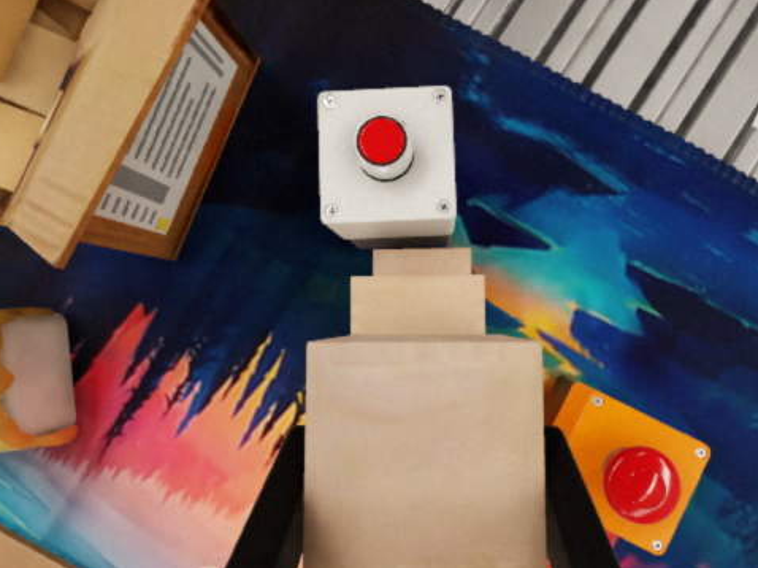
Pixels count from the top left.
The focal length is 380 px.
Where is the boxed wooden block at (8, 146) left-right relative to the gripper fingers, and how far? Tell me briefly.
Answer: Roughly 19.9cm left for the boxed wooden block at (8, 146).
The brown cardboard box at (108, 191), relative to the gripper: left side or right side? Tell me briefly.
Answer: The brown cardboard box at (108, 191)? left.
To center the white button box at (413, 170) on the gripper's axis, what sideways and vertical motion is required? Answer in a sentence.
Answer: The in-plane displacement from the gripper axis to the white button box at (413, 170) amounts to 0.8cm left and 6.4cm up.
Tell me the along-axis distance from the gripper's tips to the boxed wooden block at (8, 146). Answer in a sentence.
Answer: That'd be 10.9cm.
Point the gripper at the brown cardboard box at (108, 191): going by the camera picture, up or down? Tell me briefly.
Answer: Up, as the camera sees it.
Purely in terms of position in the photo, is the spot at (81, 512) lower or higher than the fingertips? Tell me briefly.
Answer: The spot at (81, 512) is lower in the photo.
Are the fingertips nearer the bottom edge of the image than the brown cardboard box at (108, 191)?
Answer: Yes.
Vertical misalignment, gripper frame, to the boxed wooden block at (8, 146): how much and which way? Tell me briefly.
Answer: Roughly 7.6cm up.
